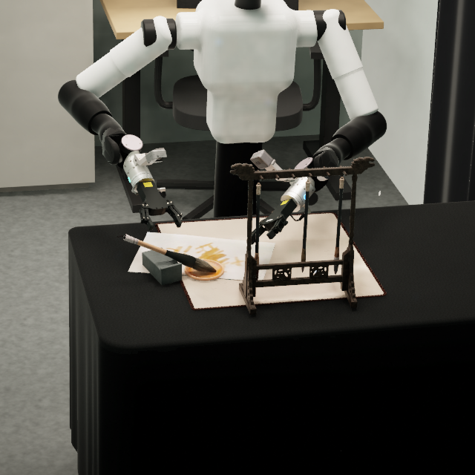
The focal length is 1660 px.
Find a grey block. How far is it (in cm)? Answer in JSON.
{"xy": [168, 269], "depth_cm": 415.3}
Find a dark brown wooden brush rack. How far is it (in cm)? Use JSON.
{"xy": [248, 172], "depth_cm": 394.0}
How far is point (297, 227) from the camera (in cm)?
449.3
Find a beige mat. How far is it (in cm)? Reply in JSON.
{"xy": [215, 297], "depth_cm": 410.5}
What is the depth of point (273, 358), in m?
3.970
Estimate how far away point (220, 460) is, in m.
4.059
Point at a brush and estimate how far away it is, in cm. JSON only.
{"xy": [188, 258], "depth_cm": 418.4}
